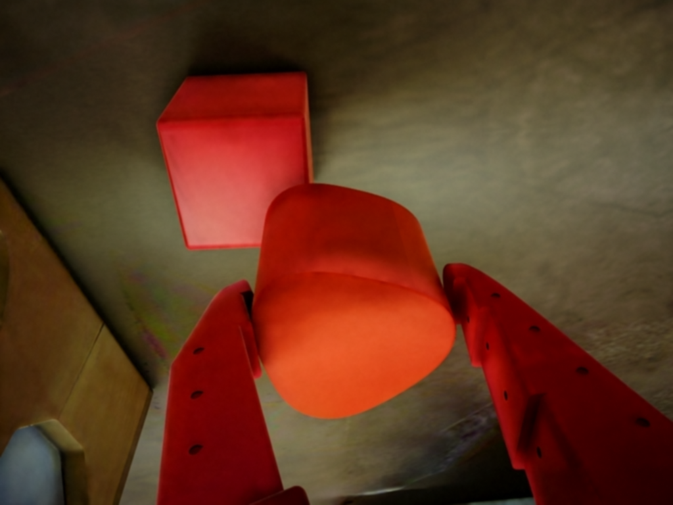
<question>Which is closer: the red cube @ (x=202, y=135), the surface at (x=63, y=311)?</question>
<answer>The red cube @ (x=202, y=135).</answer>
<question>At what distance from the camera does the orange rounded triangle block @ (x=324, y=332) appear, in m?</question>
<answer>0.09m.</answer>
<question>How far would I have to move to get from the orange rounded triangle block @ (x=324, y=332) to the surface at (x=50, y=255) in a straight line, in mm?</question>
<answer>134mm.</answer>
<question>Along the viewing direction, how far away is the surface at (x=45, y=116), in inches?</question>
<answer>6in.</answer>
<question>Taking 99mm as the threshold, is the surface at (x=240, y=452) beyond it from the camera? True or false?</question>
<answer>False.</answer>
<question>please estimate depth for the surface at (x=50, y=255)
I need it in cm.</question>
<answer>18cm.</answer>
